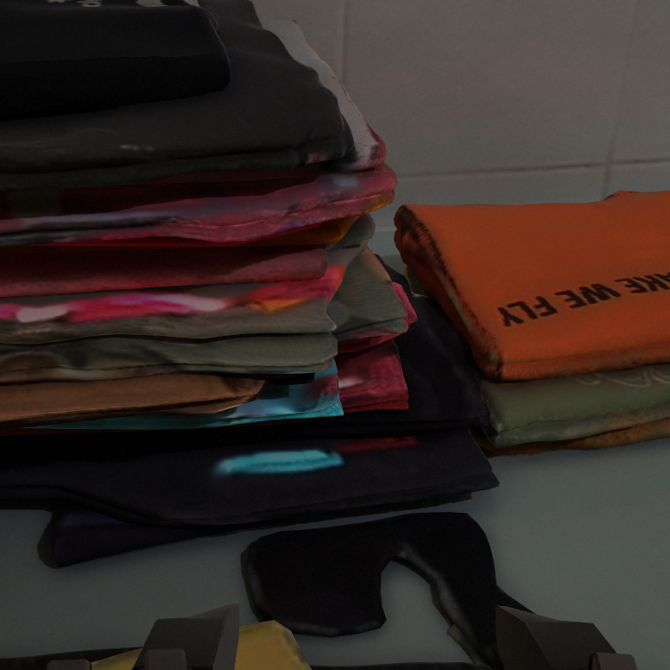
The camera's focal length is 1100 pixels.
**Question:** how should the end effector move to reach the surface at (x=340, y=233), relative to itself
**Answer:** 0.002 m to the left, then 0.087 m up, then 0.230 m forward

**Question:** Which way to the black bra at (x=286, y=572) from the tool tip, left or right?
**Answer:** Left

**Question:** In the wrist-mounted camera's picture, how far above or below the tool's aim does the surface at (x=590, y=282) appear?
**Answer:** 0.065 m up

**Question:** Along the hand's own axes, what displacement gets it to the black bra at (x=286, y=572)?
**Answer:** 0.025 m to the left, then 0.052 m down, then 0.215 m forward

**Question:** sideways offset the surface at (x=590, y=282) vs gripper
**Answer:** 0.129 m to the right

